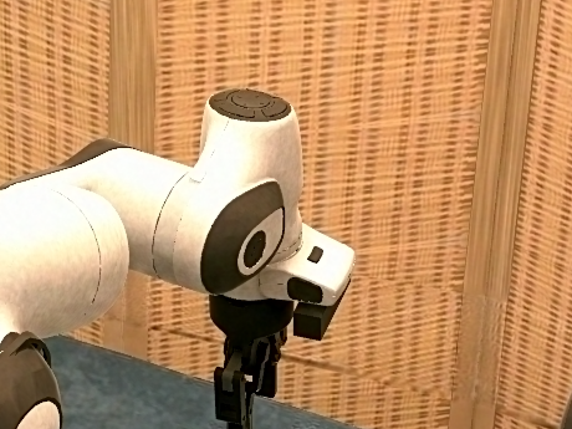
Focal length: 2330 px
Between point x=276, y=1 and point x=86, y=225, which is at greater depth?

point x=276, y=1

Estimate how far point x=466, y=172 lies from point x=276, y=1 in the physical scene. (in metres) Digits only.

0.39

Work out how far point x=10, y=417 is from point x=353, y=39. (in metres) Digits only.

1.49

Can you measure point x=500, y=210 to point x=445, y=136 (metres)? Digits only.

0.15

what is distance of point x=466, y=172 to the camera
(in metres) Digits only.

3.09

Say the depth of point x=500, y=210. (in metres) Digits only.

3.13

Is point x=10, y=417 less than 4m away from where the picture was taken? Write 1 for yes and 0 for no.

1

